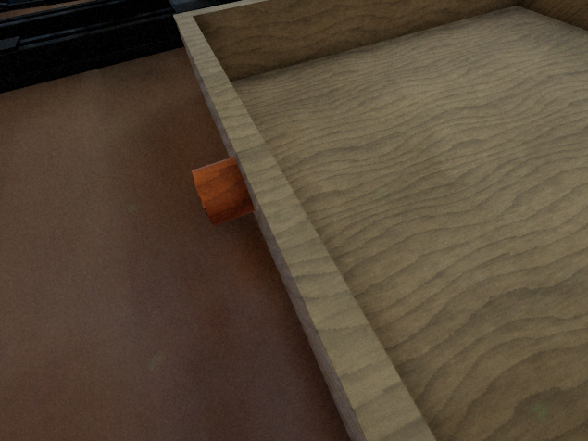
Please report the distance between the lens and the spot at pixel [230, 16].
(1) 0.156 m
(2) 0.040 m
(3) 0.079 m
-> 1
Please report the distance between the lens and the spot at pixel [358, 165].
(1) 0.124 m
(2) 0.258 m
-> 1
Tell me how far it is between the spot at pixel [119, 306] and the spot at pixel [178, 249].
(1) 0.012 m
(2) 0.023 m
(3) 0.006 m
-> 2
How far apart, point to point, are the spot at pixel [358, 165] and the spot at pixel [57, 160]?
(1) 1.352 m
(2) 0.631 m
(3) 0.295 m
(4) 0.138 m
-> 4
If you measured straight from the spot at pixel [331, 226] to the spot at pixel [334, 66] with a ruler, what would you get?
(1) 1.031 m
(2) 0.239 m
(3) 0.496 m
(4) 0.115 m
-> 4
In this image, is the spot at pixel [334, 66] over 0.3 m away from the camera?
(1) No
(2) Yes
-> 1
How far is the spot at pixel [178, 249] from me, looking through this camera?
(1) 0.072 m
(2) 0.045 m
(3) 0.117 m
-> 3
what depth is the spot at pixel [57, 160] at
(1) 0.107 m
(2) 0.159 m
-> 2
